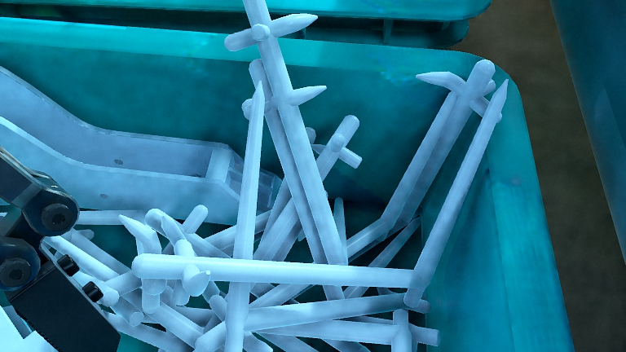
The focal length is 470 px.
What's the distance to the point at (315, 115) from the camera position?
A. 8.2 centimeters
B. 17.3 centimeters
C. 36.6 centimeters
B
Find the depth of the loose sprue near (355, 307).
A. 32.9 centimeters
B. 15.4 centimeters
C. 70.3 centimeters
B
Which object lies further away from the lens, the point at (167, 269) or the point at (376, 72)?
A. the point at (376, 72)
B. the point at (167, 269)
A
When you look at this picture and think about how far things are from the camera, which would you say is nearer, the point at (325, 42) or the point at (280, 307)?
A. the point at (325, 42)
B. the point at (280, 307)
B
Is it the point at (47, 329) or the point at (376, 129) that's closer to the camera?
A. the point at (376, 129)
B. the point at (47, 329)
B
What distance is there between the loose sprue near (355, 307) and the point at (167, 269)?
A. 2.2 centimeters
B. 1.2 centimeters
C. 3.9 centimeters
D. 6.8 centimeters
D
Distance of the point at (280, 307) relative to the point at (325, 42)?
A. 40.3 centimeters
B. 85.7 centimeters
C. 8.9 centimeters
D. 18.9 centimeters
C
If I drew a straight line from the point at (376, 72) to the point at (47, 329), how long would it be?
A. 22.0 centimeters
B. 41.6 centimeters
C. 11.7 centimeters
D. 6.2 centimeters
C
